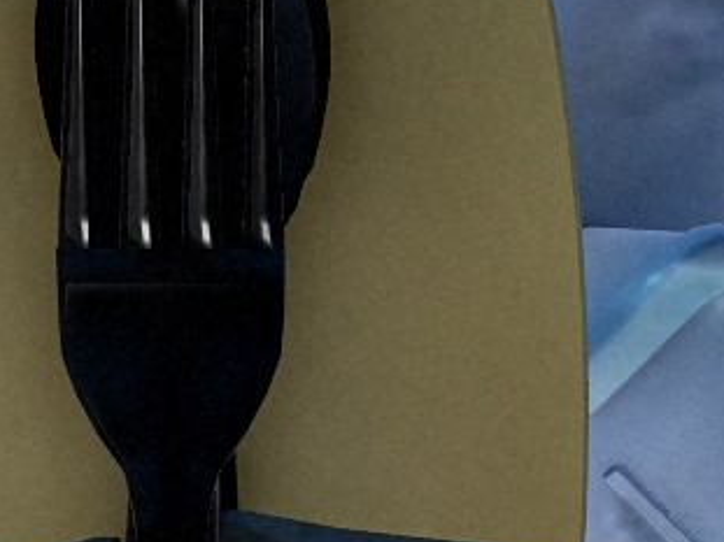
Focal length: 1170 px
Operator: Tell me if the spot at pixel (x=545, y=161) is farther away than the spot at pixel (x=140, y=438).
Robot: Yes.
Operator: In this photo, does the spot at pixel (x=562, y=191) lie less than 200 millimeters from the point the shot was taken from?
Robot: Yes.
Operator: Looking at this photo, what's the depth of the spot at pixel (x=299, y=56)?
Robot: 121 millimeters.
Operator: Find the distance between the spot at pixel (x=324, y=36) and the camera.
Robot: 124 millimeters.
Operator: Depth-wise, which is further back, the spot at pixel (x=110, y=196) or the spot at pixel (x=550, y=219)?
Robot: The spot at pixel (x=550, y=219).
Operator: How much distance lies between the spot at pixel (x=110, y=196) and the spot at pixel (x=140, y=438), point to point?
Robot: 27 millimeters.
